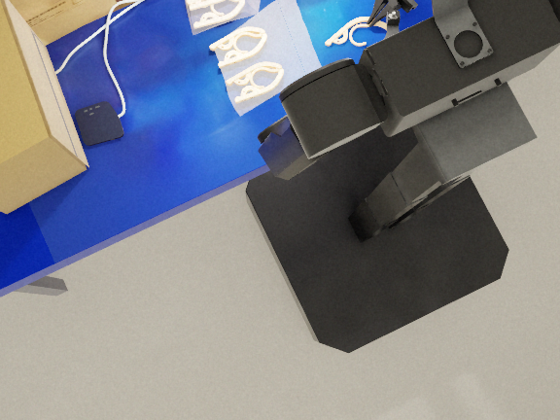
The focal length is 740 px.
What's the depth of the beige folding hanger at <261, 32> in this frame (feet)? I'd say 5.5 feet.
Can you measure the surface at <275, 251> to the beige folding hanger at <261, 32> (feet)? They're about 2.3 feet apart.
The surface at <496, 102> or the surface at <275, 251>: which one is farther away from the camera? The surface at <275, 251> is the farther one.
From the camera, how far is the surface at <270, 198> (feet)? The camera is 7.0 feet from the surface at <270, 198>.
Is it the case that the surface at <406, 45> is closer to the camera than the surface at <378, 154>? Yes.
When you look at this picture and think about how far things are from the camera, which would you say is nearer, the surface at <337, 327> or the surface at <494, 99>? The surface at <494, 99> is closer.
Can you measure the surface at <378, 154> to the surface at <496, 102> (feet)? The distance is about 3.4 feet.
